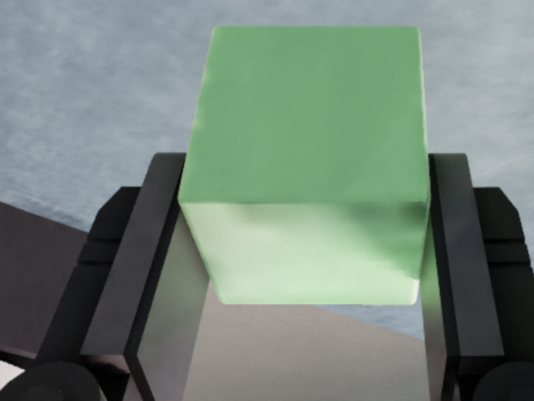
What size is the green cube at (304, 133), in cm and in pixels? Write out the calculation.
Physical size: about 4.7 cm
Opposite edges: (304, 25), (304, 304)
Size in pixels = 304 - 25 = 279 px
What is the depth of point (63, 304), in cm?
8.7
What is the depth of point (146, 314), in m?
0.081
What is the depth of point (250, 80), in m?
0.105
